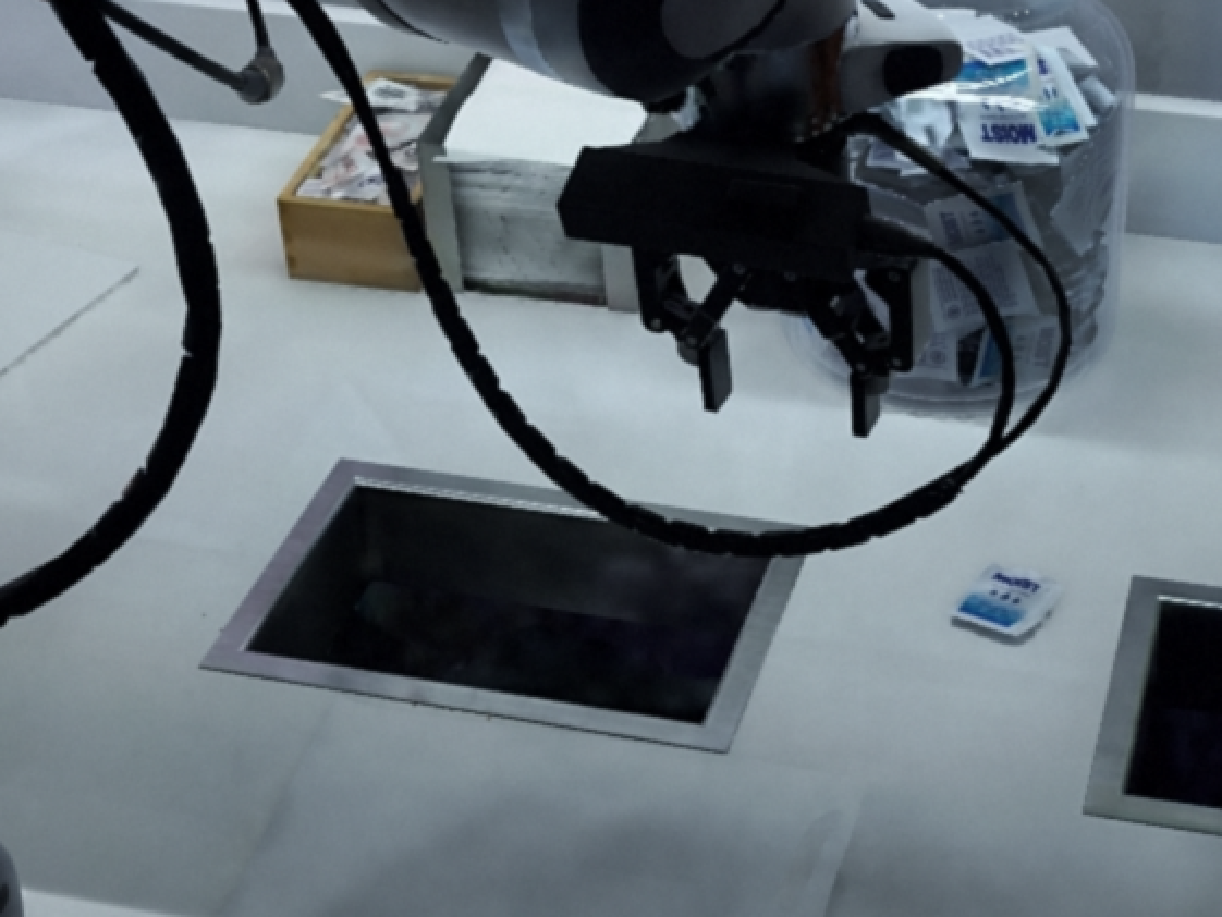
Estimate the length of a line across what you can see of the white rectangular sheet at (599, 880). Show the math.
Physical size ≈ 27.7 cm
Edges: (266, 829), (823, 915)
Size in pixels = √((823 - 266)² + (915 - 829)²) = 564 px
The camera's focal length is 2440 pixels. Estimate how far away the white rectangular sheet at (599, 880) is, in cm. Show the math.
Distance = focal length × physical size / size in pixels = 2440 × 27.7 / 564 = 119.8 cm
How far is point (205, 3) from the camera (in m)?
1.710
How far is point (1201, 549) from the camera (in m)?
1.376
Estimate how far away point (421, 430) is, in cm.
146.2
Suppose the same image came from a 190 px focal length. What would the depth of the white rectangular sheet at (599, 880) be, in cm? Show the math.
Distance = focal length × physical size / size in pixels = 190 × 27.7 / 564 = 9.3 cm
